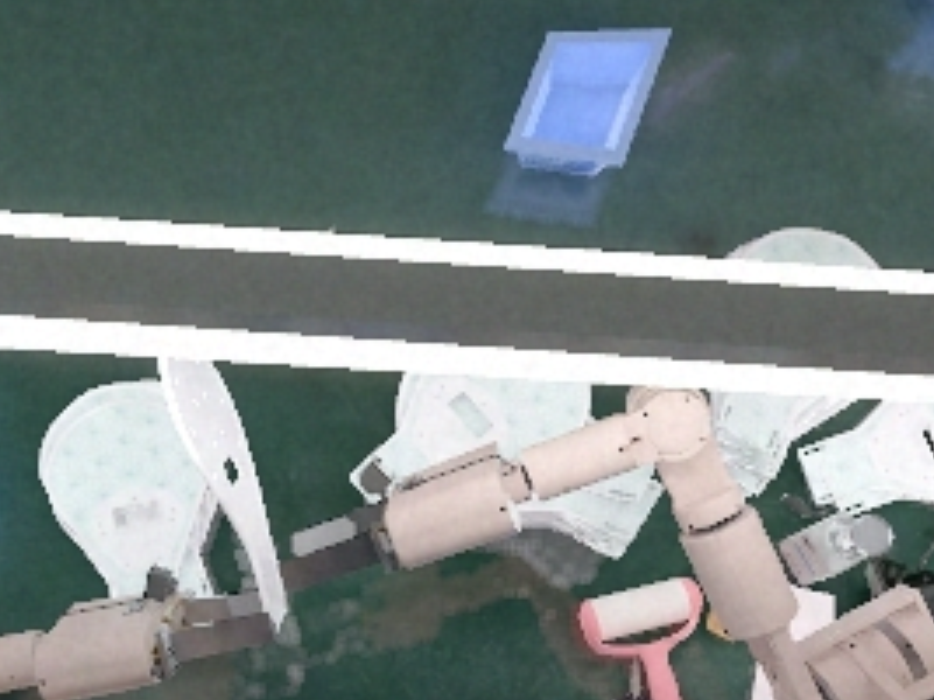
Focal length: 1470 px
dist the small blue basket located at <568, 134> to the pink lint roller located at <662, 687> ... 2.1 feet
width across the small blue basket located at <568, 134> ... 0.4 feet
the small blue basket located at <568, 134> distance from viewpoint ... 5.8 feet
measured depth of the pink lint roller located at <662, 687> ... 5.1 feet
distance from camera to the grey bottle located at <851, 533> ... 4.9 feet
